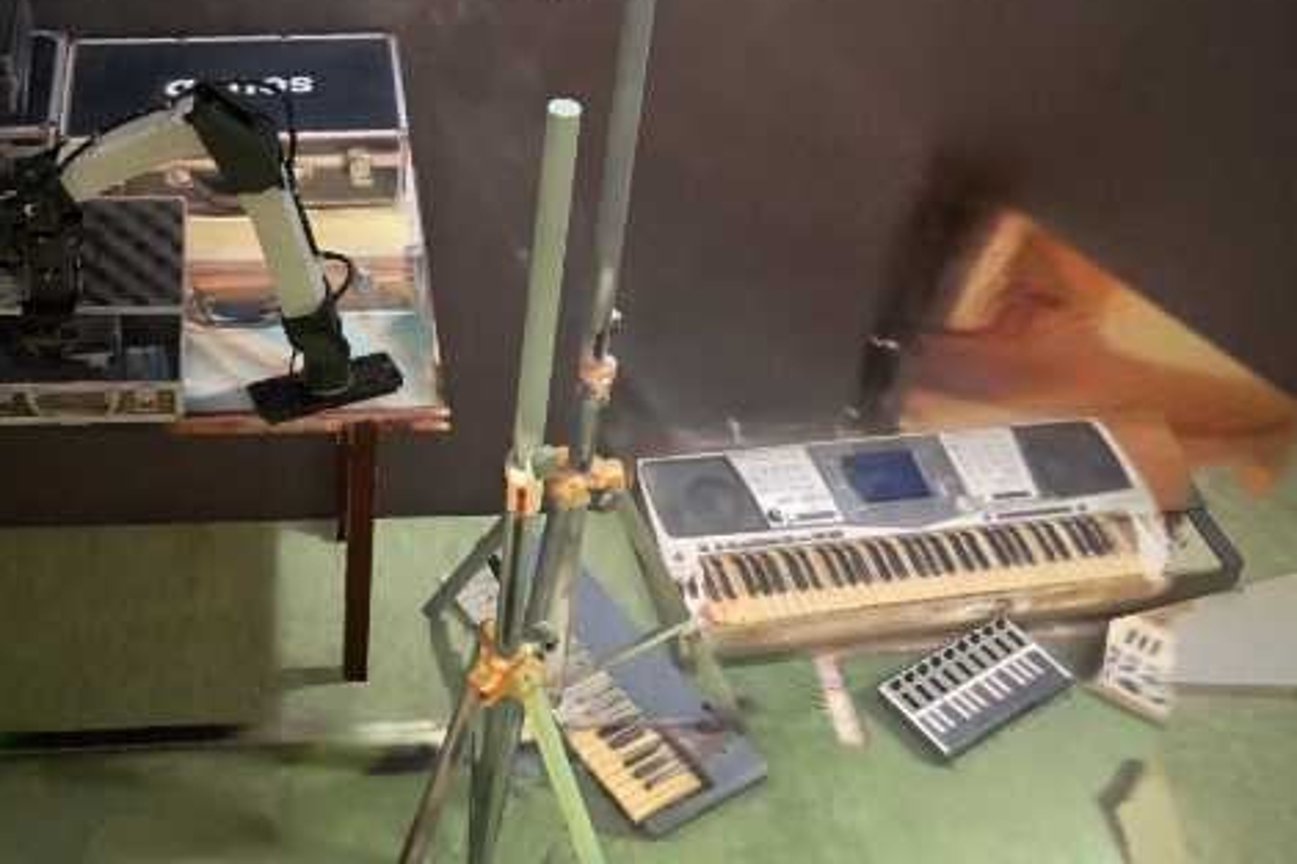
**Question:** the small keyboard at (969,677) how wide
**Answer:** 0.16 meters

